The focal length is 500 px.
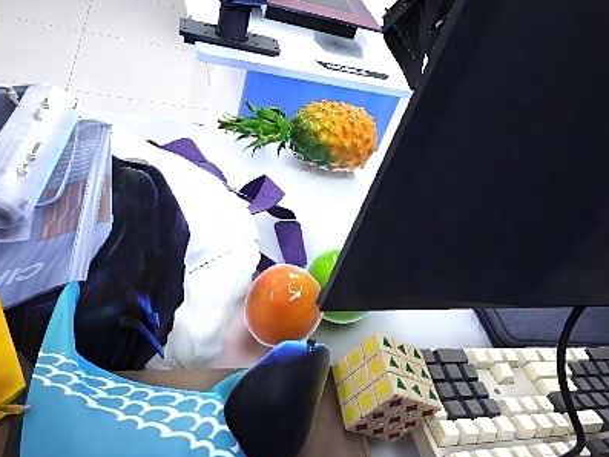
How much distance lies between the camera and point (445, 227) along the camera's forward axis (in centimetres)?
26.6

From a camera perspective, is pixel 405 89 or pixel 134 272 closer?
pixel 134 272

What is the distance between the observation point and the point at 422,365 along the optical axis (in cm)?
42.9

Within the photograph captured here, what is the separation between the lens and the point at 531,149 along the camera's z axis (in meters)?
0.230

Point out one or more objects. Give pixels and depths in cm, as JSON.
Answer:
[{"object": "black cloth", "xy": [148, 292], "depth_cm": 40.0}, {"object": "white bag", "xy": [207, 296], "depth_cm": 42.0}, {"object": "small puzzle cube", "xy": [388, 394], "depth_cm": 37.9}]

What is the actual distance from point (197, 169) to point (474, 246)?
364mm

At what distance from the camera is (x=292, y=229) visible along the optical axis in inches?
23.76

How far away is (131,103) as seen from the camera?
2.090 metres

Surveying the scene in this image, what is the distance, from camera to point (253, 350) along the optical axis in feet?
1.568

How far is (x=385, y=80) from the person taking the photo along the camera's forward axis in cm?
107.8

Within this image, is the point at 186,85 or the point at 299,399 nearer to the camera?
the point at 299,399

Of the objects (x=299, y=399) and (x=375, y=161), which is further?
(x=375, y=161)

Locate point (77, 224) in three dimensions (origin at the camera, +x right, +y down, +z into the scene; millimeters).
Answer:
(-205, -4, 456)

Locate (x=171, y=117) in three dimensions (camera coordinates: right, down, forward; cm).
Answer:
(-56.3, -47.1, 209.8)

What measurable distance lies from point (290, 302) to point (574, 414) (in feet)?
0.768

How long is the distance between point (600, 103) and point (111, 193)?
42.6 cm

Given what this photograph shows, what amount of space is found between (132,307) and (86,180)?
203 mm

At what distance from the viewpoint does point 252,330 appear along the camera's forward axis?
18.03 inches
